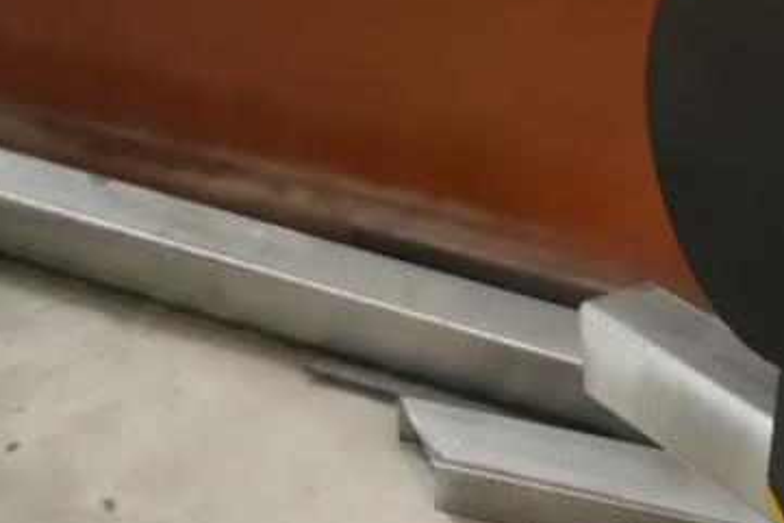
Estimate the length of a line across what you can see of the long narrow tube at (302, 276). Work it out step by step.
Real size ≈ 3.4 cm
Edges: (286, 331), (314, 236)
Apparent size = √((314 - 286)² + (331 - 236)²) = 99 px
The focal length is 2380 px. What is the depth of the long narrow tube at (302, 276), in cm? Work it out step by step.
Depth = focal length × real size / apparent size = 2380 × 3.4 / 99 = 81.7 cm
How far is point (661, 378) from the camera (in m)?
0.559
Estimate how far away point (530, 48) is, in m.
0.753
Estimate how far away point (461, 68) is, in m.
0.767
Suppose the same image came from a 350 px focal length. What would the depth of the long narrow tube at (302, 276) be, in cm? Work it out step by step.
Depth = focal length × real size / apparent size = 350 × 3.4 / 99 = 12.0 cm
